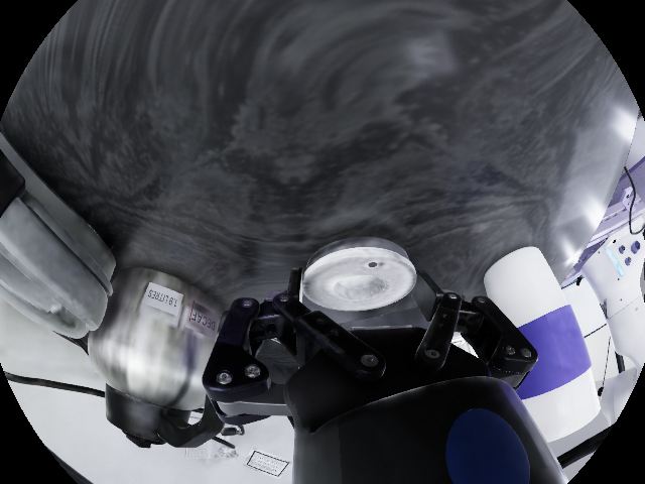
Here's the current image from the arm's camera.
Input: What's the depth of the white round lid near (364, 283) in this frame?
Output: It's about 17.8 centimetres away.
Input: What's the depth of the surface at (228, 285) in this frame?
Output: It's about 20.7 centimetres away.
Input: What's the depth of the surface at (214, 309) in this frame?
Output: It's about 21.9 centimetres away.
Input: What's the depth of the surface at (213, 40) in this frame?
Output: It's about 6.1 centimetres away.
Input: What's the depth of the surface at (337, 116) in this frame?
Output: It's about 9.0 centimetres away.
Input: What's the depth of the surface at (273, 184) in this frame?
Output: It's about 11.8 centimetres away.
